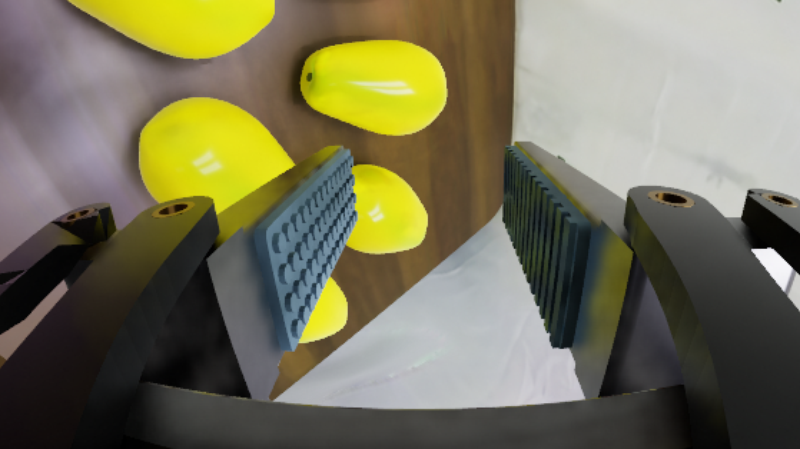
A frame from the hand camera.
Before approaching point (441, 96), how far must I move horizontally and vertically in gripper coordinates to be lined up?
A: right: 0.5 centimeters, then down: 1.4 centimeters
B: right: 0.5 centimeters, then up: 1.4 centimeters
B
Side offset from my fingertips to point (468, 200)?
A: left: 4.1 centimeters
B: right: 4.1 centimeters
B
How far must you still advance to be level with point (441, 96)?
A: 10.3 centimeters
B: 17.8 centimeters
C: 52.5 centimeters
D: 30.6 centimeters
B
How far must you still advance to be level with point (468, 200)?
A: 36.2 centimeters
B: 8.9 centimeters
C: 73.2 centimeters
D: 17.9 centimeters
A
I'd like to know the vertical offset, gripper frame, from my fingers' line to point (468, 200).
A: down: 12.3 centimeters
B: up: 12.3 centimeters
A
